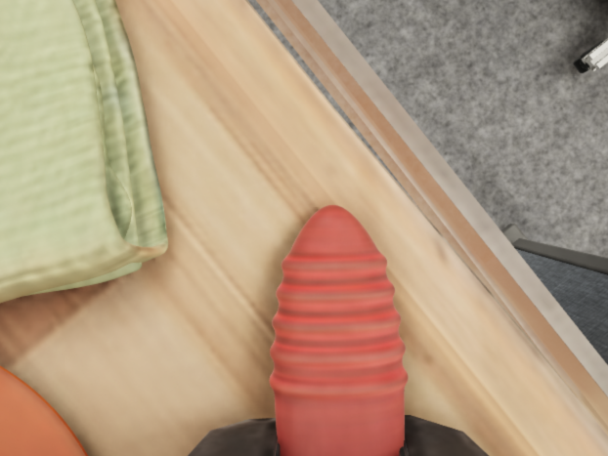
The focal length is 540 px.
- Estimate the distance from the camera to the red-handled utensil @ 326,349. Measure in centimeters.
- ~8.4 centimeters
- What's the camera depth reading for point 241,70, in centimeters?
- ~9.7 centimeters
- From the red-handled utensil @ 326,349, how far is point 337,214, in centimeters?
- ~2.3 centimeters
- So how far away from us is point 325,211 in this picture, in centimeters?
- ~9.3 centimeters
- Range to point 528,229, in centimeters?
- ~68.8 centimeters
